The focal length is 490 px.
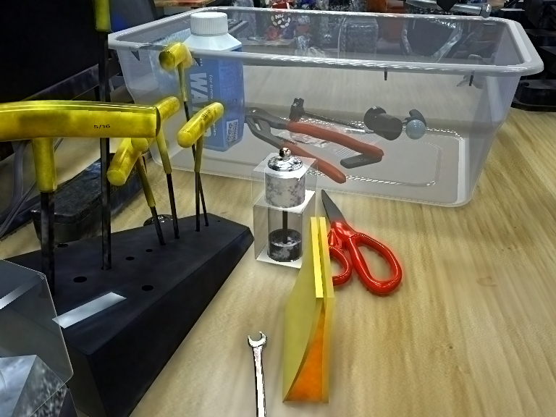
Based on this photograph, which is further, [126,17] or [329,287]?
[126,17]

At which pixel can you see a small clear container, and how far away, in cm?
[274, 226], 37.1 cm

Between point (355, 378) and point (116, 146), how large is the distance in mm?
439

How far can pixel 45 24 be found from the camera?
50.9cm

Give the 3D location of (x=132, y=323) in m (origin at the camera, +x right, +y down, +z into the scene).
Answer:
(-0.080, 0.063, 0.272)

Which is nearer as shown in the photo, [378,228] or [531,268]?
[531,268]

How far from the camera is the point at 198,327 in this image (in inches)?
12.87

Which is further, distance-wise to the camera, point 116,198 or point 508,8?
point 508,8

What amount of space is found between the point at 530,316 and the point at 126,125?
0.286 metres

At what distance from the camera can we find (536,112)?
28.14 inches

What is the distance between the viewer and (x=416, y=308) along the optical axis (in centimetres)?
34.2

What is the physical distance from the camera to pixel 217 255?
362mm

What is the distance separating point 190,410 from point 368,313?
135mm

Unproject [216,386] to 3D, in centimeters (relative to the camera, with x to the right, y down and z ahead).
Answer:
(-3.6, 10.2, 28.4)

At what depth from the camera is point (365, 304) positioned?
0.346m

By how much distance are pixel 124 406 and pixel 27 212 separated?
25.2 centimetres

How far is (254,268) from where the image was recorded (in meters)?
0.385

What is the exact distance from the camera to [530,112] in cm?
71.5

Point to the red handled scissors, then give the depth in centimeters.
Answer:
[342,232], 41.4 centimeters

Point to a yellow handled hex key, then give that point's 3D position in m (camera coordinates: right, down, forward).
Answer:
(137, 119), at (-0.073, -0.046, 0.257)
